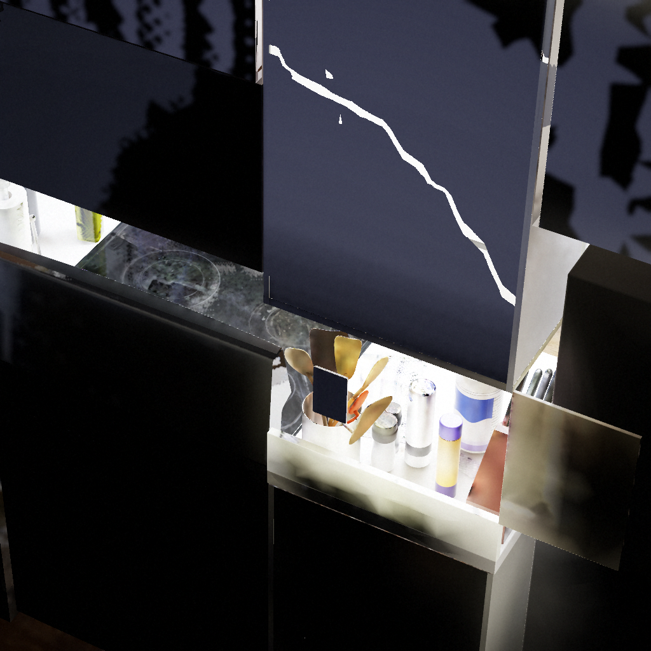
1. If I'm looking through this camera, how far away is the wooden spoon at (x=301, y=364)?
approx. 4.13 m
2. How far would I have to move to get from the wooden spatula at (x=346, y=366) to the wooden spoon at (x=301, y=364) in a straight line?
approx. 0.10 m
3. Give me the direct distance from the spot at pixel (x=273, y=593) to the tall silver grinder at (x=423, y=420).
approx. 0.61 m
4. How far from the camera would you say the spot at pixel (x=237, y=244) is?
approx. 3.81 m
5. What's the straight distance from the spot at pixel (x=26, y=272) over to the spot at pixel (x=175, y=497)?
approx. 0.62 m
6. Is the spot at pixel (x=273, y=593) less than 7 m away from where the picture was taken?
yes
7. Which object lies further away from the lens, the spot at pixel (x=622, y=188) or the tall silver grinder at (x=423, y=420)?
the tall silver grinder at (x=423, y=420)
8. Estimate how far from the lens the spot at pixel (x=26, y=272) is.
approx. 4.26 m
